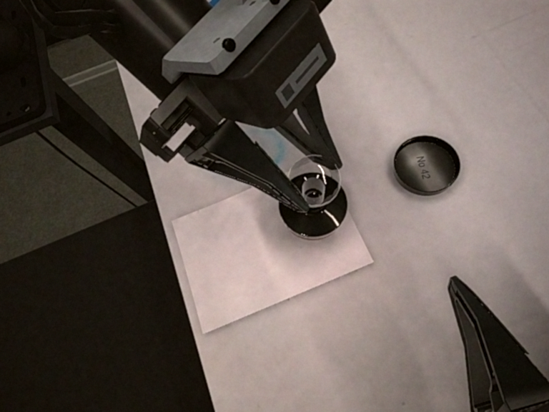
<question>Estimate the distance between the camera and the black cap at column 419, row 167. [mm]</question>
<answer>319</answer>
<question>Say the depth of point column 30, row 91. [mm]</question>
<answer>394</answer>
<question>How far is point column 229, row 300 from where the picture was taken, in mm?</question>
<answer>301</answer>
